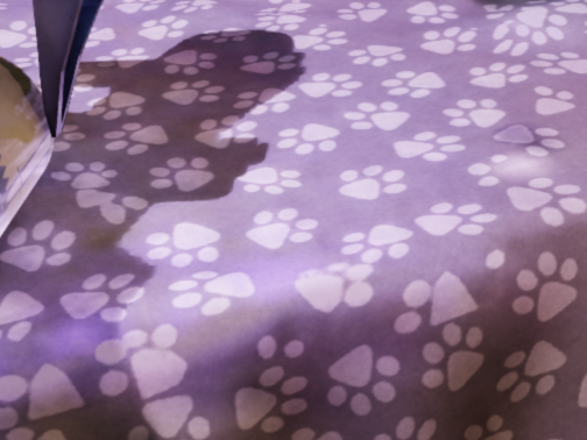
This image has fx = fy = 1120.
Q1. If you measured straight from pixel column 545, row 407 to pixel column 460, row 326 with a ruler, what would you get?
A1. 7.9 cm

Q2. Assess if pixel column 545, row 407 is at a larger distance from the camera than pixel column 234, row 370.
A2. yes

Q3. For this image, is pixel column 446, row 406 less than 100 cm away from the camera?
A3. yes

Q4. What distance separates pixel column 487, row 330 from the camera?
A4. 51.8 cm

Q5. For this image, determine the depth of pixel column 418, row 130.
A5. 58.7 cm

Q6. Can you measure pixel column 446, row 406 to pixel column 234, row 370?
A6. 10.9 cm

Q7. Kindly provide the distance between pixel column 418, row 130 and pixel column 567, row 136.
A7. 7.5 cm

